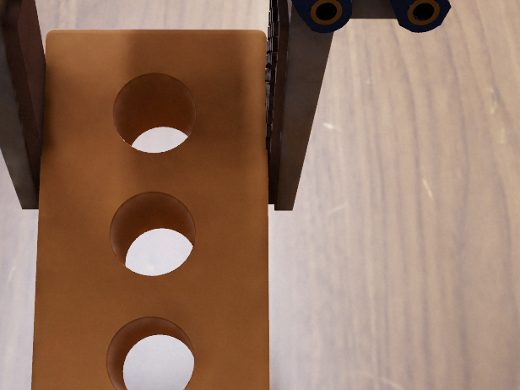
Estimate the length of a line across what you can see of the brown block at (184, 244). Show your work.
True size: about 5.2 cm
Endpoints: (37, 243), (268, 245)
Size in the image = sqrt((268 - 37)^2 + (245 - 243)^2) = 231 px
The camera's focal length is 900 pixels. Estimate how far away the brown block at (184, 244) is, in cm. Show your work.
Depth = focal length * true size / size in the image = 900 * 5.2 / 231 = 20.3 cm
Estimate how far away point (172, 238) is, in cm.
32.9
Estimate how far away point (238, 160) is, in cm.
20.7
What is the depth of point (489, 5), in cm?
39.6
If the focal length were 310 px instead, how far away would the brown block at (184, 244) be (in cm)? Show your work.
Depth = focal length * true size / size in the image = 310 * 5.2 / 231 = 7.0 cm
